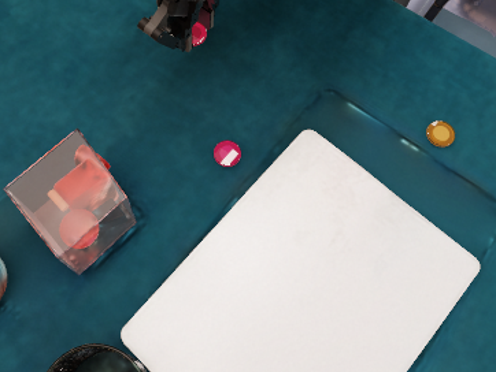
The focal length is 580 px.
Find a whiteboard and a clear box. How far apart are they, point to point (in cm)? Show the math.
Whiteboard: at (232, 327), depth ~ 56.0 cm
Clear box: at (58, 209), depth ~ 51.1 cm
Gap in the image plane ~ 20.0 cm
Depth gap = 56.0 - 51.1 = 4.9 cm
Distance = sqrt(gap in the image plane**2 + depth gap**2) = sqrt(20.0**2 + 4.9**2) = 20.6 cm
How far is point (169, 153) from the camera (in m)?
0.635
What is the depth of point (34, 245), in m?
0.601
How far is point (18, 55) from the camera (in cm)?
69.0
